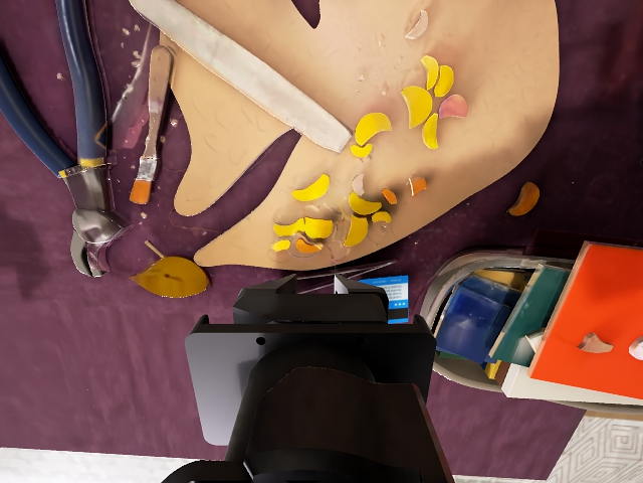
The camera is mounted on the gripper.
From this vantage point, how far off is the long flat whitish strip seen at (210,55), in cm? Round it. Just the number.
21
In three-dimensional space, how far apart are the blue handled pliers seen at (76,36) and the square orange tile seen at (598,272), in cm? Round it. Just the number.
40
From the camera, how far is the blue handled pliers seen at (76,36), in cm? Round it. Just the number.
20
From the camera's point of view, is the dark blue slab seen at (467,308) or the square orange tile seen at (598,272) farther away?
dark blue slab
Which one is more distant from the lens: the spot at (146,310) or the spot at (213,50)?
spot at (146,310)
